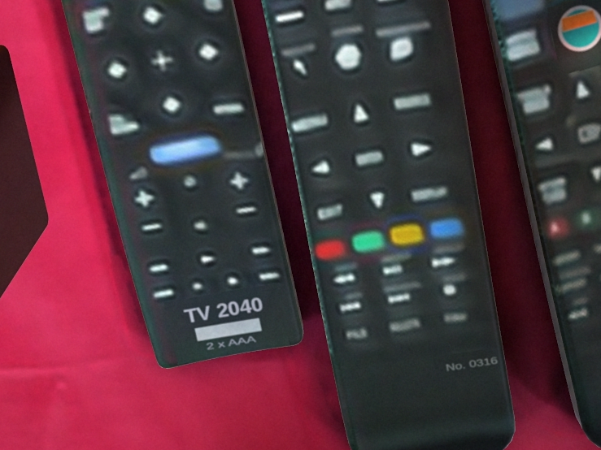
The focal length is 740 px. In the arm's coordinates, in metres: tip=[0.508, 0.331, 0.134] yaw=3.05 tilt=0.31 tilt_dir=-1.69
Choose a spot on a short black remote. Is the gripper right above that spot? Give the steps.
Short black remote: at (206, 128)
Going straight down, the gripper lands at: (347, 74)
Offset right in the image ≈ -0.037 m
Offset up in the image ≈ -0.014 m
Image right, in the arm's axes = (cos(yaw), sin(yaw)) = (cos(3.05), sin(3.05)) = (-0.996, 0.091)
Image up, in the arm's axes = (-sin(yaw), cos(yaw)) = (-0.091, -0.996)
Move = offset right × image right + offset up × image up = -0.037 × (-0.996, 0.091) + (-0.014) × (-0.091, -0.996) = (0.038, 0.011) m
Goal = tip + move = (0.508, 0.331) + (0.038, 0.011) = (0.546, 0.342) m
Length of the move = √(0.038² + 0.011²) = 0.040 m
Lined up (within 0.02 m)? 0.040 ≥ 0.02, so no
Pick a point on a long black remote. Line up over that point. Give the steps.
Long black remote: at (408, 228)
Going straight down, the gripper lands at: (347, 74)
Offset right in the image ≈ 0.016 m
Offset up in the image ≈ -0.041 m
Image right, in the arm's axes = (cos(yaw), sin(yaw)) = (cos(3.05), sin(3.05)) = (-0.996, 0.091)
Image up, in the arm's axes = (-sin(yaw), cos(yaw)) = (-0.091, -0.996)
Move = offset right × image right + offset up × image up = 0.016 × (-0.996, 0.091) + (-0.041) × (-0.091, -0.996) = (-0.012, 0.042) m
Goal = tip + move = (0.508, 0.331) + (-0.012, 0.042) = (0.496, 0.373) m
Length of the move = √((-0.012)² + 0.042²) = 0.044 m
Lined up to begin with (within 0.02 m)? 0.044 ≥ 0.02, so no
